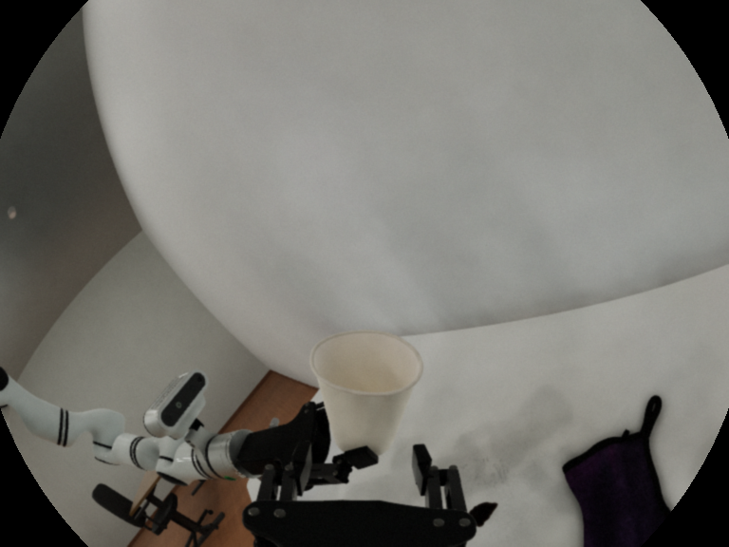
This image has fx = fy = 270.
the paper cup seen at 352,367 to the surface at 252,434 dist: 15 centimeters
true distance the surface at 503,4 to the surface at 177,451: 64 centimeters
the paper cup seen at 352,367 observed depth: 20 centimeters
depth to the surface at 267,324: 164 centimeters
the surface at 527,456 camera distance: 22 centimeters
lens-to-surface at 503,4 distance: 14 centimeters
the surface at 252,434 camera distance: 23 centimeters
